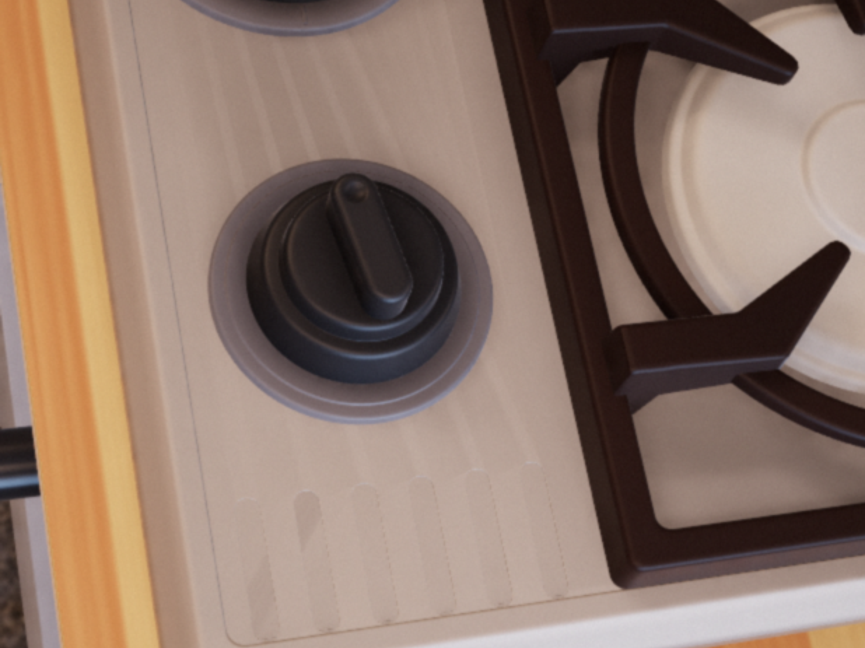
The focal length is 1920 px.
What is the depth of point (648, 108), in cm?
35.9
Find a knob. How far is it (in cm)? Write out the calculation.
Position in the image: (367, 244)
Edge pixels: (280, 207), (431, 358)
Size in the image = sqrt((431 - 280)^2 + (358 - 207)^2) = 214 px
True size ≈ 3.6 cm
Depth = focal length * true size / size in the image = 1920 * 3.6 / 214 = 32.3 cm
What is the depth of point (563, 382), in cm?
33.4
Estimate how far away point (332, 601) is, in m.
0.31
